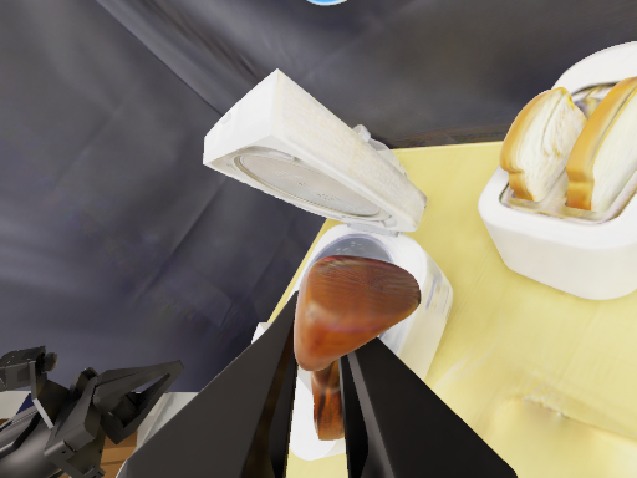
The axial distance from the jaws to the white rice cooker at [263, 126] is 8 centimeters.
You point straight at the white rice cooker at [263, 126] after moving 4 centimeters to the left and 7 centimeters up.
